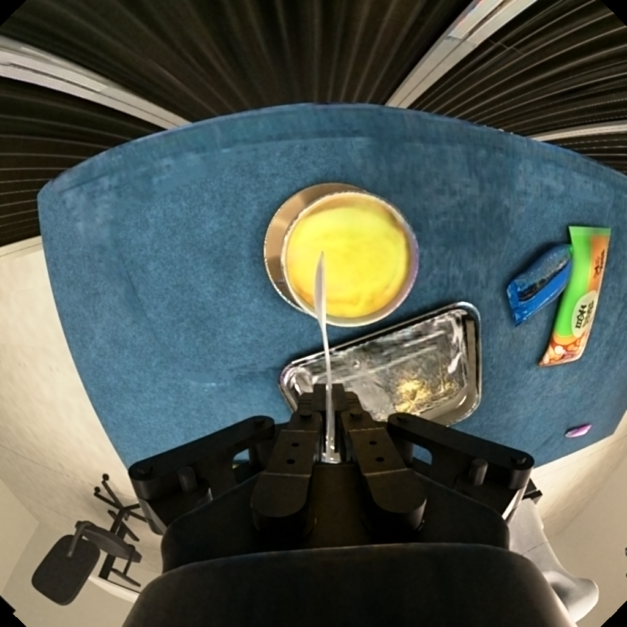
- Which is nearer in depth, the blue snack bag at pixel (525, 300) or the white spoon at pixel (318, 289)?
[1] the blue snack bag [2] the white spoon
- [2] the white spoon
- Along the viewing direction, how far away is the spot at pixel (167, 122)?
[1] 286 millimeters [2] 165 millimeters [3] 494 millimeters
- [3] 494 millimeters
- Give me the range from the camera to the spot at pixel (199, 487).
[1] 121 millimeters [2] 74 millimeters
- [2] 74 millimeters
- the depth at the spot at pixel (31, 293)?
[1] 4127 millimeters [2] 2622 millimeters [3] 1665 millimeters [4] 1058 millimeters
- [4] 1058 millimeters
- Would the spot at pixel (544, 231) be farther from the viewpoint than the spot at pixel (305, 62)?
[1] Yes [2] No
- [2] No
